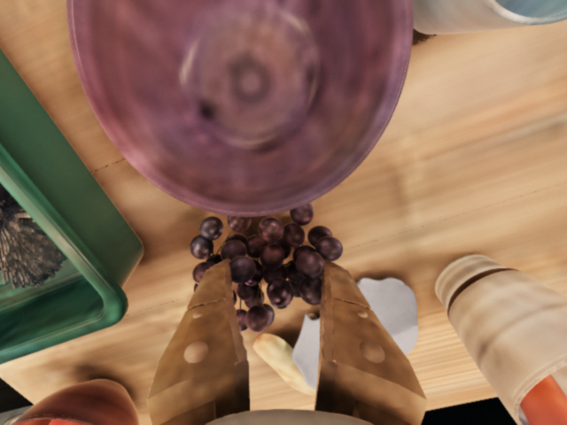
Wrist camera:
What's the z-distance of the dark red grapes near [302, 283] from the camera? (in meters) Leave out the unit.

0.16

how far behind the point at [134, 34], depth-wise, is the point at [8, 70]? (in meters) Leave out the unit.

0.02

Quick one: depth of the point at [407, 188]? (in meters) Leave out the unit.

0.21

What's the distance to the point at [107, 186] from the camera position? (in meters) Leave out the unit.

0.19

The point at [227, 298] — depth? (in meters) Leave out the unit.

0.12

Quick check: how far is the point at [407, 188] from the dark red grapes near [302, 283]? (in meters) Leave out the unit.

0.13

